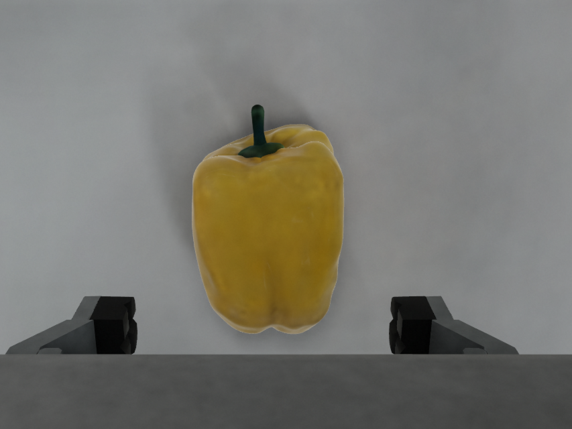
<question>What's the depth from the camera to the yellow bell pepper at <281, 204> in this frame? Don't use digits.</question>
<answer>Two hundred seventy-one millimetres</answer>
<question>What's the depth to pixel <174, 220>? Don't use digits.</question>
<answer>Three hundred thirty-eight millimetres</answer>
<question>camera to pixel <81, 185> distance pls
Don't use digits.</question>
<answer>Three hundred thirty-three millimetres</answer>
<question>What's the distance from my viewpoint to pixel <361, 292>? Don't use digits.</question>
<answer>Three hundred forty-seven millimetres</answer>
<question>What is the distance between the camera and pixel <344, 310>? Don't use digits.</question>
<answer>Three hundred forty-eight millimetres</answer>
